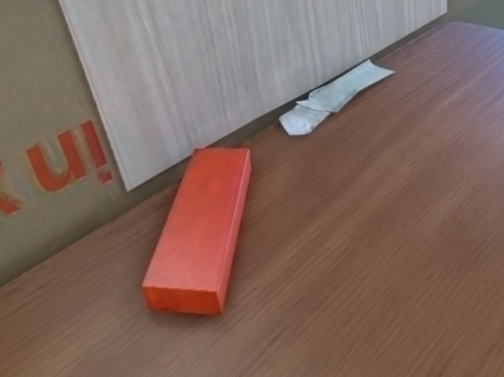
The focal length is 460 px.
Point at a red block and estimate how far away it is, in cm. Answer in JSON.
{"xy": [199, 287], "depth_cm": 16.3}
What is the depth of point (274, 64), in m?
0.267
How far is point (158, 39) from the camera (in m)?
0.216
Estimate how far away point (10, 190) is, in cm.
19.2
